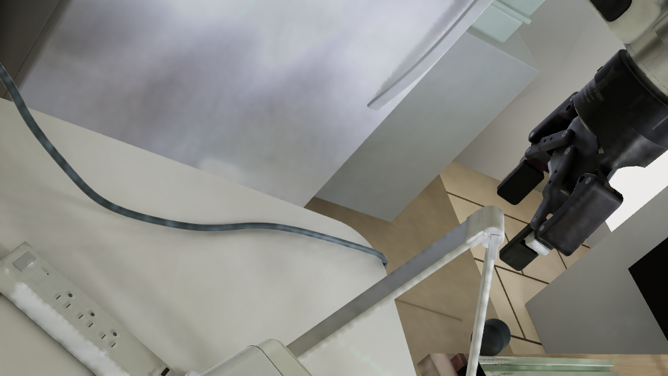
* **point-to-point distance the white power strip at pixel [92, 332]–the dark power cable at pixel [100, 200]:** 16.1 centimeters
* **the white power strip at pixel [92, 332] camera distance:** 87.2 centimeters
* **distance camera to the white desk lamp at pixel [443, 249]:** 74.4 centimeters
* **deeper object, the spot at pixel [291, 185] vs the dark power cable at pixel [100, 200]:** the spot at pixel [291, 185]
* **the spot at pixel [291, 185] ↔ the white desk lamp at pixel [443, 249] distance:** 138.7 centimeters
